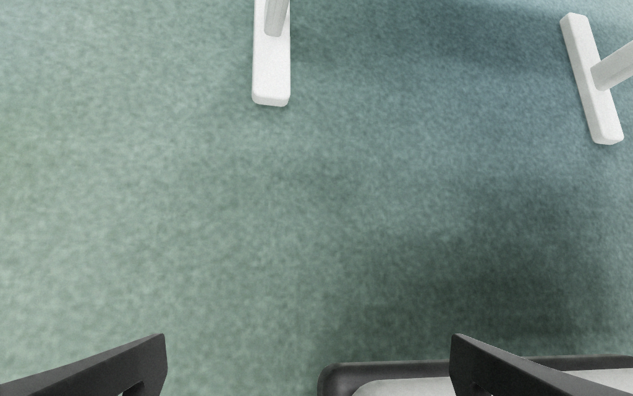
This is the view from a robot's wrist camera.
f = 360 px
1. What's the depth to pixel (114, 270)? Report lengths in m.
0.455 metres
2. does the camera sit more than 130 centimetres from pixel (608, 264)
Nope
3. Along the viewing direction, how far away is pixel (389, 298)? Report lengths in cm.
53.9 centimetres
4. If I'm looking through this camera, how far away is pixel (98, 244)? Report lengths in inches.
18.1 inches
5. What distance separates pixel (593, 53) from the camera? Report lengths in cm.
80.3 centimetres
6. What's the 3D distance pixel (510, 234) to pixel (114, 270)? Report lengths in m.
0.629 metres
